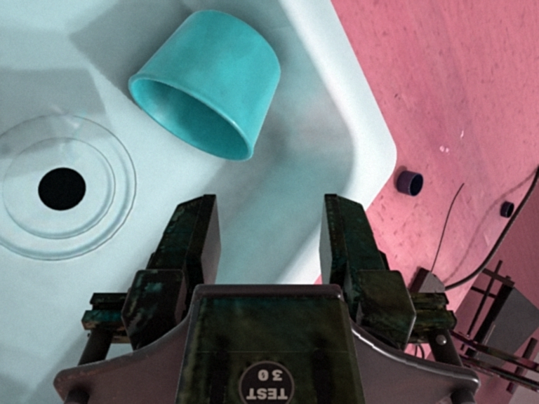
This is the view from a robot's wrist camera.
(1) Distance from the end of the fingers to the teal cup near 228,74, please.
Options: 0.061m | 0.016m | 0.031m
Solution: 0.061m
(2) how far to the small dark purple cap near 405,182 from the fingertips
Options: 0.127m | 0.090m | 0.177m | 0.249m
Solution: 0.249m
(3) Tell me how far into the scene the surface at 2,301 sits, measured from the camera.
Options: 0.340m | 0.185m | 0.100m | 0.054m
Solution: 0.185m
